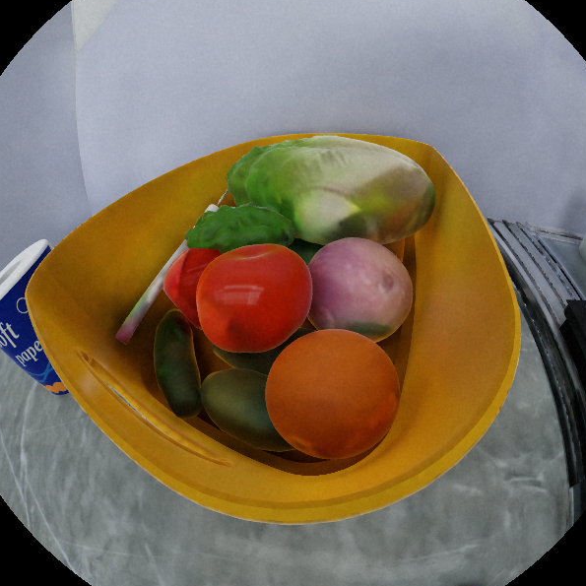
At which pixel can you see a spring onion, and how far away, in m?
[156,284], 0.161 m

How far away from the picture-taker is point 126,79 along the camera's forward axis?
259 mm

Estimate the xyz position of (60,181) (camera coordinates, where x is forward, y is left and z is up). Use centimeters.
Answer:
(33.0, 49.4, 22.9)

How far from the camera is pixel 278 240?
0.162 metres

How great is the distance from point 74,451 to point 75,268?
0.484ft

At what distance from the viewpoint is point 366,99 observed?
23.2 centimetres

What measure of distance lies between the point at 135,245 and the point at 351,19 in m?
0.339

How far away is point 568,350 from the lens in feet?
0.416

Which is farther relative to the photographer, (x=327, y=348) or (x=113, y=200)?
(x=113, y=200)

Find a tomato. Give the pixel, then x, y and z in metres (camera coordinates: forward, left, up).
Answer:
[266,280], at (0.107, 0.011, 0.005)

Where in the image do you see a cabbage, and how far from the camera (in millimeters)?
[371,207], 143 millimeters

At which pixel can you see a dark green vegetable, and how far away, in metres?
(172, 335), 0.154 metres

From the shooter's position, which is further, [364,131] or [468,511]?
[364,131]

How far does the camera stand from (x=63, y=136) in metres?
0.298

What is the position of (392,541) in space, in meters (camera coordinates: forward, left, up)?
(0.077, -0.050, -0.130)

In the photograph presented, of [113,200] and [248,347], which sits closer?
[248,347]

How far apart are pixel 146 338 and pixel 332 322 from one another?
14.7 cm

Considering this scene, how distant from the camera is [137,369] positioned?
15.2 centimetres

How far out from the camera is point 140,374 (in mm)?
151

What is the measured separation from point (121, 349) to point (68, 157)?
0.529 meters

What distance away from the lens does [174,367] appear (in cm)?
12.7
